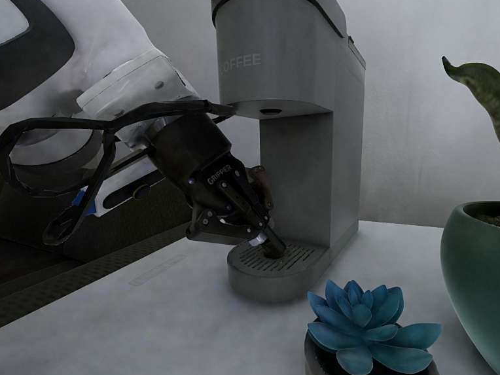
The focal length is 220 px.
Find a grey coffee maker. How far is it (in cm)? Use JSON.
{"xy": [258, 28], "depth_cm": 18.2}
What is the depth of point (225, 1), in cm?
19.6
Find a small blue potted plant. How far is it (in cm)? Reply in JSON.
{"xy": [374, 365], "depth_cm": 10.3}
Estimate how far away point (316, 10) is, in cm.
20.1
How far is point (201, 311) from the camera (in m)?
0.214
